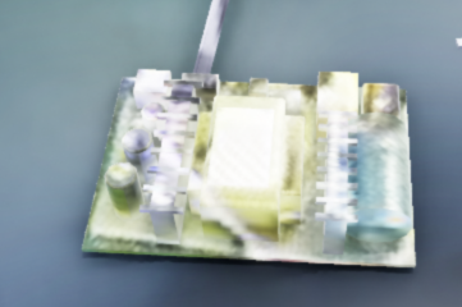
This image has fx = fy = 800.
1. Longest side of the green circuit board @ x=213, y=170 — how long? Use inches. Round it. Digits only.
4
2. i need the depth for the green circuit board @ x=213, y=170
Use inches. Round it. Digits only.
10
